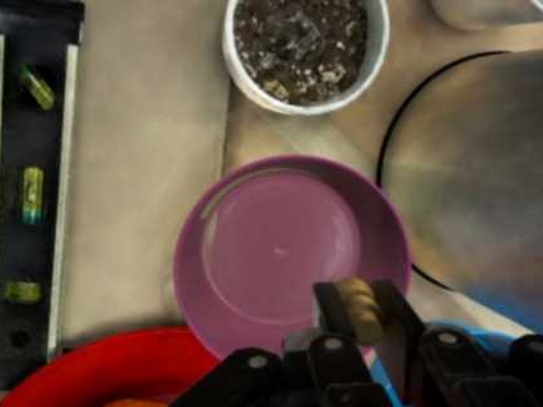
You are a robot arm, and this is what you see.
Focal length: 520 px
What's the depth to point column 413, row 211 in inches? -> 11.1
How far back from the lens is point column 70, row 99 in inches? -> 10.7
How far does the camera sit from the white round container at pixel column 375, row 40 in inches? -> 10.3
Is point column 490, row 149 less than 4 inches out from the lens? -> no
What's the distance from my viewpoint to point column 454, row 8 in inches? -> 11.4
